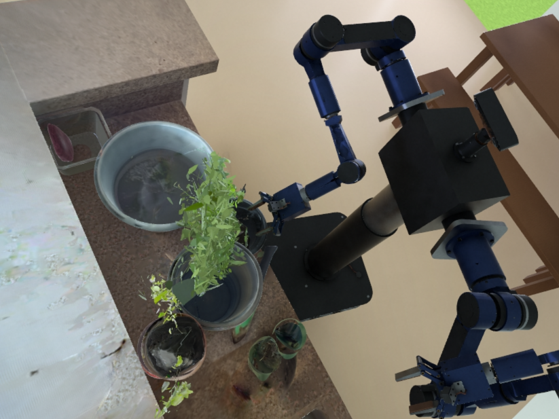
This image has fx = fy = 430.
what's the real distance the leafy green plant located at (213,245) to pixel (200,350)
approx 0.31 meters
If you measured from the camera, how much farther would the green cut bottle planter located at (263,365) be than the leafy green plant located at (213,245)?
Around 0.37 meters, I think.
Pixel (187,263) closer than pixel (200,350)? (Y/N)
N
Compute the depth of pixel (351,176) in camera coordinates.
Roughly 1.14 meters from the viewpoint.
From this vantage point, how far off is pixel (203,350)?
Around 1.07 meters.
